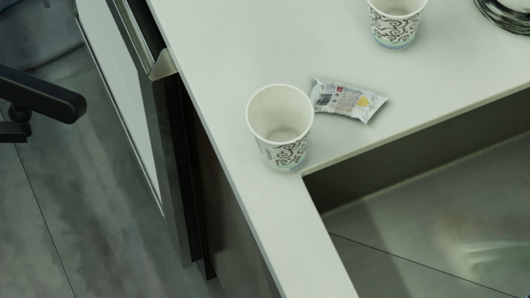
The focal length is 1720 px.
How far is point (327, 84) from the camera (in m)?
2.367
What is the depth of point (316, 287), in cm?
224.7
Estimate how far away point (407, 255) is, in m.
2.451
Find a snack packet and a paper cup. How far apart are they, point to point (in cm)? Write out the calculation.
Snack packet: pixel (333, 93), depth: about 235.6 cm
Paper cup: pixel (275, 132), depth: about 233.3 cm
Gap across the image: about 9.5 cm
Depth gap = 235.6 - 233.3 = 2.3 cm
Distance = sqrt(gap across the image^2 + depth gap^2) = sqrt(9.5^2 + 2.3^2) = 9.8 cm
